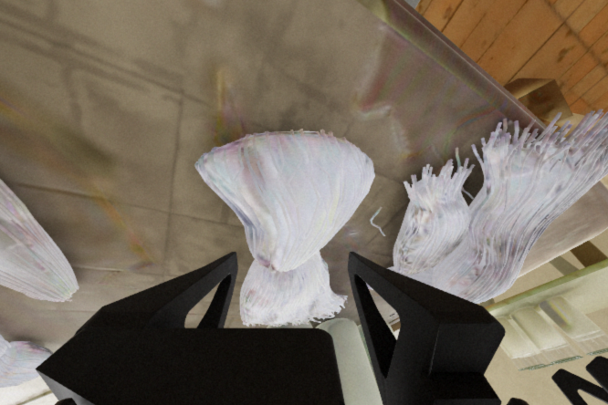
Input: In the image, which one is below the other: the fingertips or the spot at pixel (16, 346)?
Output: the spot at pixel (16, 346)
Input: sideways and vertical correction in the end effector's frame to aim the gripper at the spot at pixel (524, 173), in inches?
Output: 6.0 in to the right, 2.1 in up
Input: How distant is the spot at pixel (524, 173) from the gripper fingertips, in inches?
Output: 6.5 in
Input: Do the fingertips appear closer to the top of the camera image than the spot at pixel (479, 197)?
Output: no
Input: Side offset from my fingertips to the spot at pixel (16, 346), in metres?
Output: 0.303 m to the left
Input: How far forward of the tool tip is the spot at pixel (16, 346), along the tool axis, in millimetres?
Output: 38 mm
